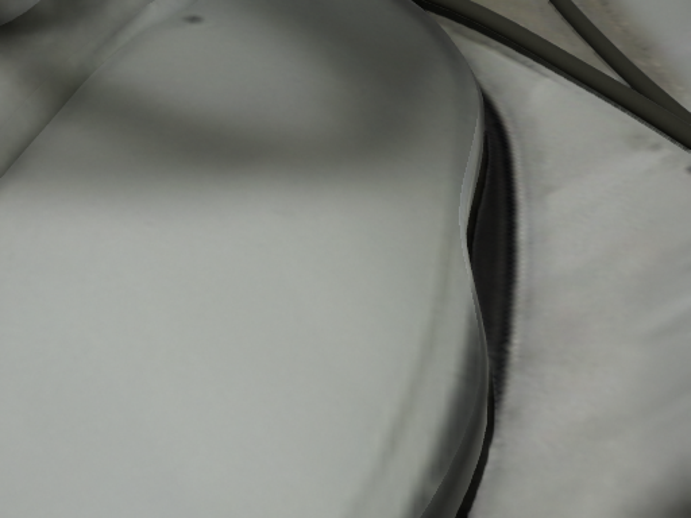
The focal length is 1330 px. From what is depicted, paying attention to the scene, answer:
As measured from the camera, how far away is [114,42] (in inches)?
13.76

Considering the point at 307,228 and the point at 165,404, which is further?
the point at 307,228

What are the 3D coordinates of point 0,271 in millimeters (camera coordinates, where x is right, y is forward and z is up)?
(-71, 273, -3)

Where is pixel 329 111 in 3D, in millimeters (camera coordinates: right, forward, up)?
(-4, 345, 38)

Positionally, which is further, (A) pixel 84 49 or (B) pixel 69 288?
(A) pixel 84 49

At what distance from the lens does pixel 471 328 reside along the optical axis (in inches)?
11.58

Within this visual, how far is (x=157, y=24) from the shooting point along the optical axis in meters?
0.36

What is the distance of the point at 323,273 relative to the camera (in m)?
0.29

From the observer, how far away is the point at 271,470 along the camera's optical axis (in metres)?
0.25

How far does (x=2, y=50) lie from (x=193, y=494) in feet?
0.46

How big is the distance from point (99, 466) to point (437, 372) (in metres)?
0.08

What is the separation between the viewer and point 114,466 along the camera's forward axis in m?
0.24

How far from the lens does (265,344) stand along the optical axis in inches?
10.59

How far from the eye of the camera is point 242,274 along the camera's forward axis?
0.28 meters

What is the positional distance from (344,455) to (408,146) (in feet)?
0.38

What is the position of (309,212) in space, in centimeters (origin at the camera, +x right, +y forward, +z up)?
(-0.8, 30.7, 1.1)

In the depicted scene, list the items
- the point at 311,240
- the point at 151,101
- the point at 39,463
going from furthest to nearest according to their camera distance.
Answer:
the point at 151,101 → the point at 311,240 → the point at 39,463

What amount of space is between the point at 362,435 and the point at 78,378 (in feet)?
0.18

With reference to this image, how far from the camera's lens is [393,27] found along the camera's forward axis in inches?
15.80

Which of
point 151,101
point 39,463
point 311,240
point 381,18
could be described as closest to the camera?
point 39,463

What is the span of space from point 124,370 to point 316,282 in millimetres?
50

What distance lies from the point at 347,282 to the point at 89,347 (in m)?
0.06
